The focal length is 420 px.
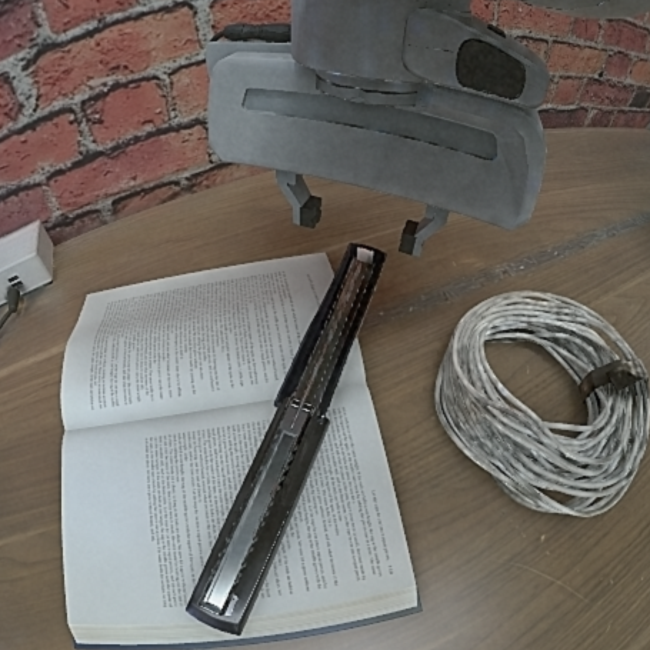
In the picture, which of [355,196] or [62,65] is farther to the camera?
[355,196]

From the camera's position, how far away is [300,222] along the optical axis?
0.939 feet

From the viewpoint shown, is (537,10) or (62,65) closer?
(62,65)

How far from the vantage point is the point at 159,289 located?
36.4 cm

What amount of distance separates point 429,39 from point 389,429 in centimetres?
25.3

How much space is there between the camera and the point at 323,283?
357 millimetres

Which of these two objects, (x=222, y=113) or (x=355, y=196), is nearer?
(x=222, y=113)

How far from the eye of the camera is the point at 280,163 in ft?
0.807

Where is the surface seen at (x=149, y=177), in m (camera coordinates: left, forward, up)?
(0.206, 0.460, 0.181)

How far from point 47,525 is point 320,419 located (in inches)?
8.86

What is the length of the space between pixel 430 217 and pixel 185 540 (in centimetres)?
25.3

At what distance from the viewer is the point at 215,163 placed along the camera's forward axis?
19.07 inches

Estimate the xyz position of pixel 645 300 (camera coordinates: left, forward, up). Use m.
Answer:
(-0.377, 0.404, 0.039)

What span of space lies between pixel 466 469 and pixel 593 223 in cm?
40.9

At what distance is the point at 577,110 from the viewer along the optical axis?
0.683 meters

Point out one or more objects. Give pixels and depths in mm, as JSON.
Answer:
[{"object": "coiled cable", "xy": [465, 396], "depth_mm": 292}, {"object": "black stapler", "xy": [315, 366], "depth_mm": 279}, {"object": "white power outlet box", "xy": [27, 270], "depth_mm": 372}]

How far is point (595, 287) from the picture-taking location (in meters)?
0.410

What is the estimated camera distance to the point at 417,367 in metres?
0.340
